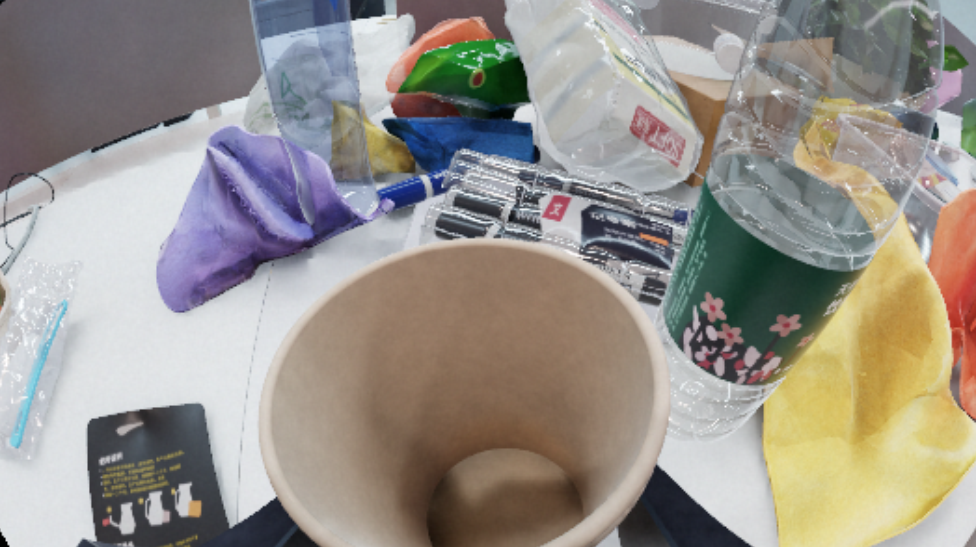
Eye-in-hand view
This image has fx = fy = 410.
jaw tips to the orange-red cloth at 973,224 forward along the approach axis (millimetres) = 65
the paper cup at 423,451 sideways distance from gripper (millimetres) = left by 22
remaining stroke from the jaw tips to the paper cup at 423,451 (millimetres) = 10
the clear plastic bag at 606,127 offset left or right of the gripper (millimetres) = right by 55
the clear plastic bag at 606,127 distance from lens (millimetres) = 215
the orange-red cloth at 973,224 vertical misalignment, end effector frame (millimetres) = up by 48
